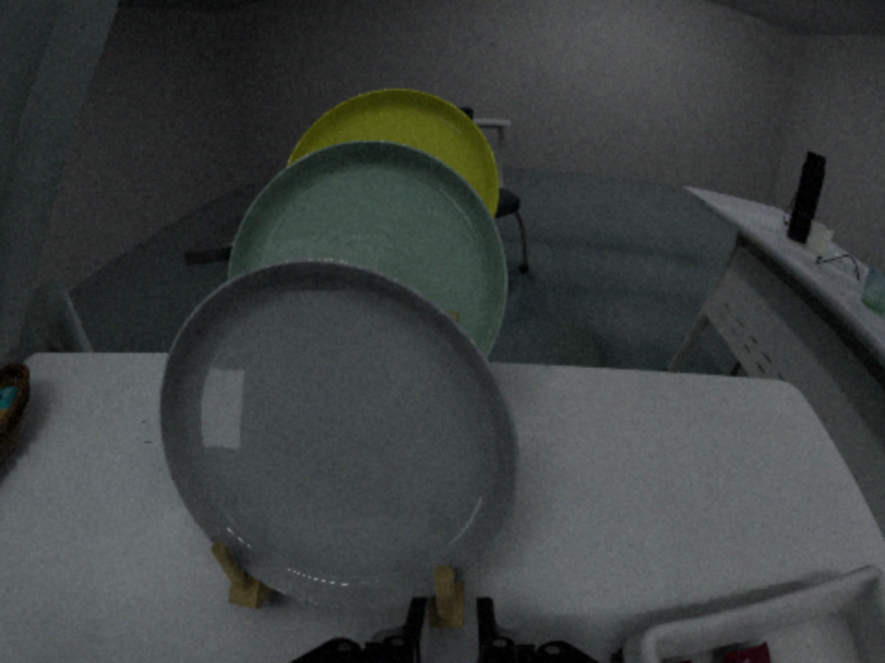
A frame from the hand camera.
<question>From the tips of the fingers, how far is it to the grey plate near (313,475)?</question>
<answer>95 millimeters</answer>
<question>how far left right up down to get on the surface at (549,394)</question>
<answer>Right by 84 millimeters, up by 101 millimeters</answer>
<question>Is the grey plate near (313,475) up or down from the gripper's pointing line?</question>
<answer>Up</answer>
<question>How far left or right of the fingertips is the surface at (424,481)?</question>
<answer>Left by 14 millimeters</answer>
